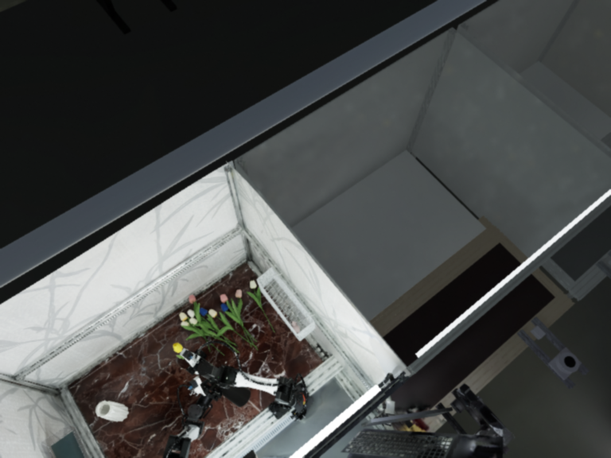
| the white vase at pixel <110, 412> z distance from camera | 2.2 m. |
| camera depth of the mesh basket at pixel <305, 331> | 2.2 m. |
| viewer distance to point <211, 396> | 2.2 m. |
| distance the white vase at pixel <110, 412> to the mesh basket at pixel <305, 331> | 1.0 m. |
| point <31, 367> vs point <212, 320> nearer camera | Point <31, 367>. |
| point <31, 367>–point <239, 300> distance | 1.0 m. |
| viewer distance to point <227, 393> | 2.3 m. |
